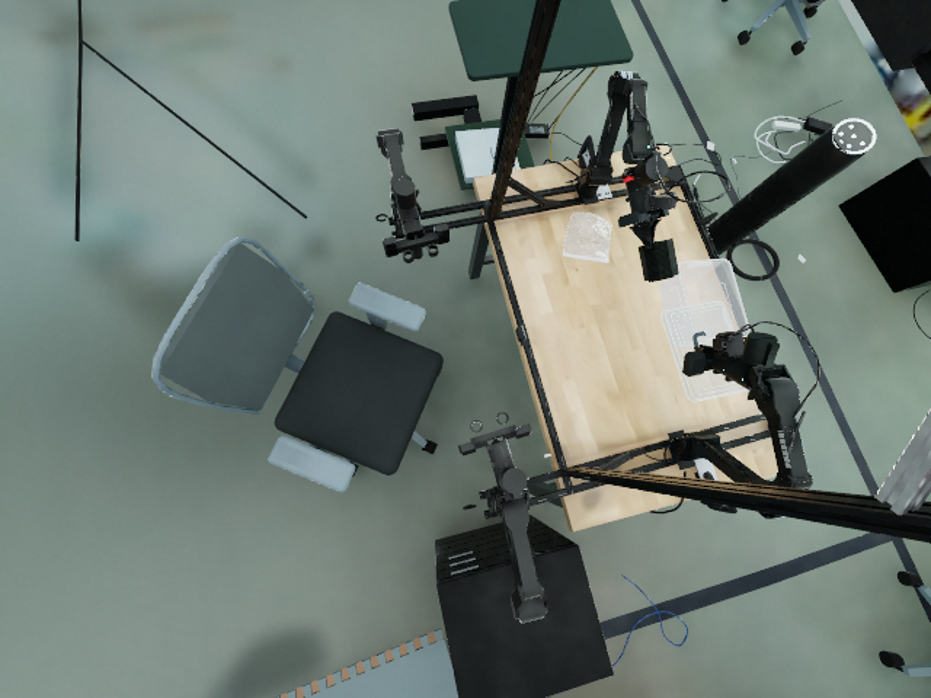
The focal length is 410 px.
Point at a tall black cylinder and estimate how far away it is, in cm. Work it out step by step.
Position in the image: (783, 186)
Edge pixels: (778, 168), (801, 199)
Size in the image = √((801 − 778)² + (199 − 168)²) = 39 px
Physical size ≈ 14.6 cm
Distance = focal length × physical size ÷ size in the image = 410 × 14.6 ÷ 39 = 153.5 cm
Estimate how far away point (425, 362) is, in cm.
155.8
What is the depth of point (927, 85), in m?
0.274
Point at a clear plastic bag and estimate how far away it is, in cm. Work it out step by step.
Position in the image: (588, 240)
Edge pixels: (585, 260), (592, 213)
Size in the image = √((592 − 585)² + (260 − 213)²) = 48 px
Physical size ≈ 15.5 cm
Distance = focal length × physical size ÷ size in the image = 410 × 15.5 ÷ 48 = 132.4 cm
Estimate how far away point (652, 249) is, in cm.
111.7
